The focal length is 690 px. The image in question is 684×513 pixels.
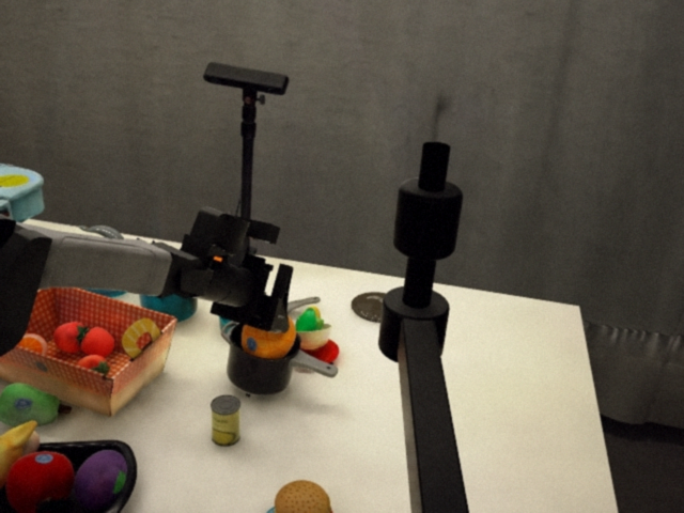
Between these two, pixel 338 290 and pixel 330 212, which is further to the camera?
pixel 330 212

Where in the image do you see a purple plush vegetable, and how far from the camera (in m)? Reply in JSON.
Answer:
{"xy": [96, 494], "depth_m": 0.860}

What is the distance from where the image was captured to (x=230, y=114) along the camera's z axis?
1.94 m

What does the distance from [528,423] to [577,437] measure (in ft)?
0.25

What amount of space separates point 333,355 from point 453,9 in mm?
1002

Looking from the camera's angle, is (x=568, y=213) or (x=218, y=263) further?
(x=568, y=213)

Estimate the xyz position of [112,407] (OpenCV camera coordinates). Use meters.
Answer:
(-0.346, 0.228, 1.042)

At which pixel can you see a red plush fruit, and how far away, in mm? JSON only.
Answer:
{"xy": [97, 340], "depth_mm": 1147}

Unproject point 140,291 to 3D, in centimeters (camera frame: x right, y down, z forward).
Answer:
(-23.5, 4.1, 80.8)

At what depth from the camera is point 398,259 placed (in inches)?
80.80

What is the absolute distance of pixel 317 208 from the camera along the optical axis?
200.2 cm

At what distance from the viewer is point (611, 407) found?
219.9 centimetres

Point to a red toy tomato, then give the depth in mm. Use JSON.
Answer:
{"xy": [42, 484], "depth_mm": 851}

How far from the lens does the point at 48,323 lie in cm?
120.0

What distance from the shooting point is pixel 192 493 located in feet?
3.07

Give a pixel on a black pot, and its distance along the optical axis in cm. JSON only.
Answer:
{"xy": [239, 366], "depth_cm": 109.0}

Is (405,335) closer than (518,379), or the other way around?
(405,335)

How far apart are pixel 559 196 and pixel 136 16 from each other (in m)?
1.26

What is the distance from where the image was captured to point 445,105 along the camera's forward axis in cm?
185.9

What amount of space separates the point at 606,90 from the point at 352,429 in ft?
3.88

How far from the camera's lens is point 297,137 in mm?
1903
